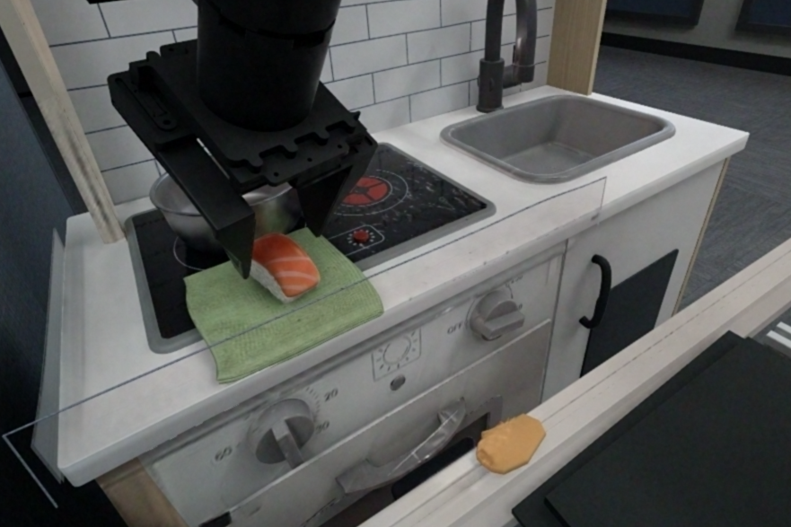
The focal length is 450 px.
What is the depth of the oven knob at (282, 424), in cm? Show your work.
Physical size ≈ 4.2 cm
Edge pixels: (269, 463), (291, 398)
Size in the image = √((291 − 269)² + (463 − 398)²) = 69 px
Distance from the camera = focal length × physical size / size in the image = 450 × 4.2 / 69 = 27.4 cm
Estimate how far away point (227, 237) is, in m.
0.220
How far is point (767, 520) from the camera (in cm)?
17.3
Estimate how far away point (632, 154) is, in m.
0.476
